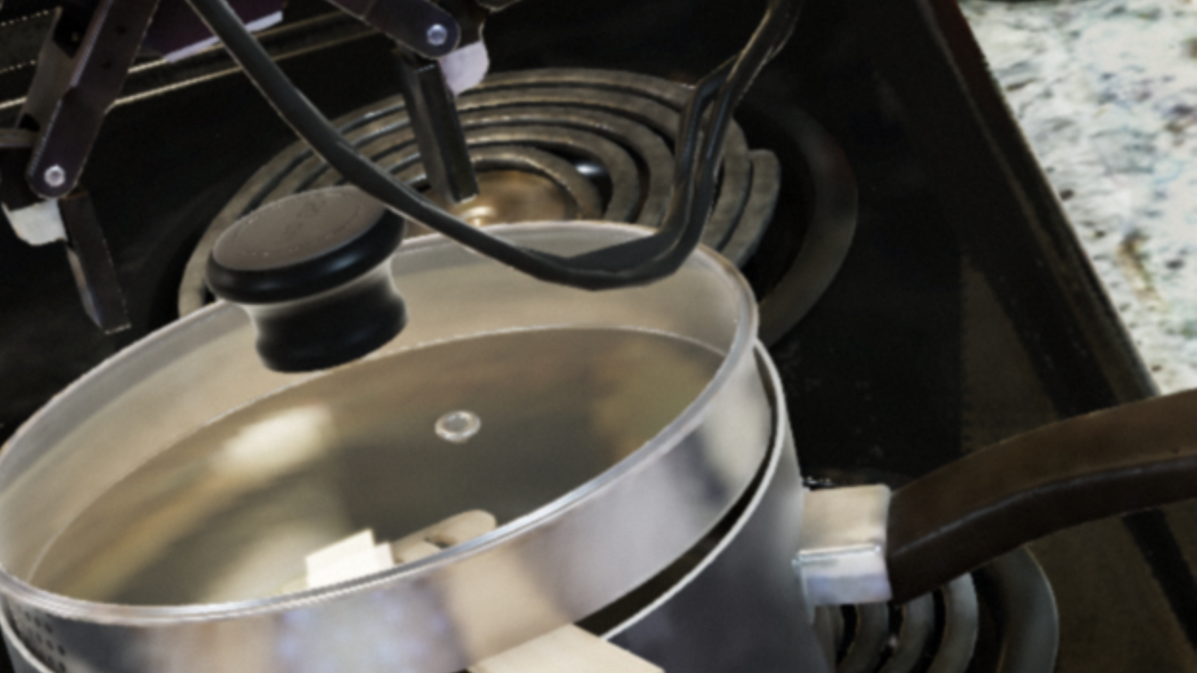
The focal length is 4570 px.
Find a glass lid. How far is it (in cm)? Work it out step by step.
Pixel: (227, 478)
Opposite edges: (2, 594), (742, 275)
Size in pixels = √((742 − 2)² + (594 − 275)²) = 806 px
Physical size ≈ 20.2 cm
Depth = focal length × physical size ÷ size in pixels = 4570 × 20.2 ÷ 806 = 114.5 cm
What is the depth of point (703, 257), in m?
1.159
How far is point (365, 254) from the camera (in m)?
1.103
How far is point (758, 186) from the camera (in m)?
1.396
